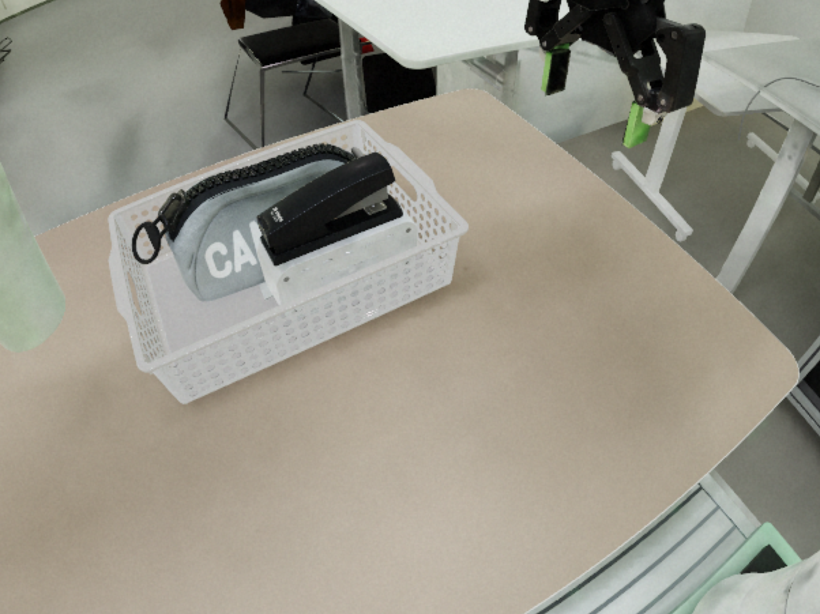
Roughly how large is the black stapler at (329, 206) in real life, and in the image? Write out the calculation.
Real size ≈ 11.5 cm
Edge pixels: (261, 233), (394, 181)
Size in pixels = √((394 - 261)² + (233 - 181)²) = 143 px
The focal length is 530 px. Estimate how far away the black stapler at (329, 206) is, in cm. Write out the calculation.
Distance from the camera = focal length × real size / size in pixels = 530 × 11.5 / 143 = 42.6 cm
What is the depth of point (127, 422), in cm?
39.0
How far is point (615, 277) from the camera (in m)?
0.508
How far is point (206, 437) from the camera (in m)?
0.386
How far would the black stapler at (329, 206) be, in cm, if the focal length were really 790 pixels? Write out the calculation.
Distance from the camera = focal length × real size / size in pixels = 790 × 11.5 / 143 = 63.5 cm
